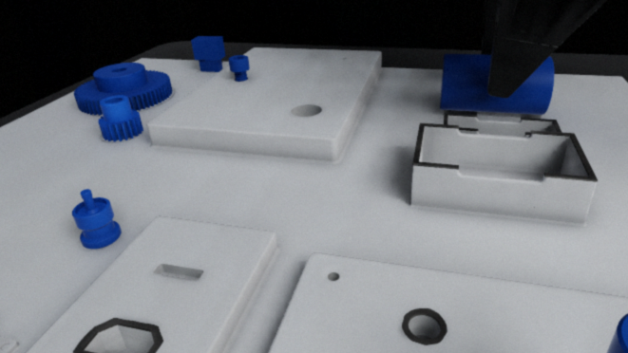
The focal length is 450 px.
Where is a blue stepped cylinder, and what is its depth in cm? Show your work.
Position in the image: (102, 221)
Opposite edges: (85, 189), (104, 246)
Size in the image = √((104 − 85)² + (246 − 189)²) = 60 px
Real size ≈ 2.3 cm
Distance from the camera = focal length × real size ÷ size in the image = 450 × 2.3 ÷ 60 = 17.2 cm
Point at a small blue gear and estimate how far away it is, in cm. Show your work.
Position in the image: (128, 125)
Opposite edges: (112, 95), (124, 139)
Size in the image = √((124 − 112)² + (139 − 95)²) = 46 px
Real size ≈ 2.6 cm
Distance from the camera = focal length × real size ÷ size in the image = 450 × 2.6 ÷ 46 = 25.4 cm
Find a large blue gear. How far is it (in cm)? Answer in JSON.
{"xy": [105, 81], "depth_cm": 29.0}
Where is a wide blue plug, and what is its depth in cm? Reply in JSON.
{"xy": [212, 51], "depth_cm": 34.5}
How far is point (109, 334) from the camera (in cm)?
12.9
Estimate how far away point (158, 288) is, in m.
0.140
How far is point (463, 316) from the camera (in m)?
0.125
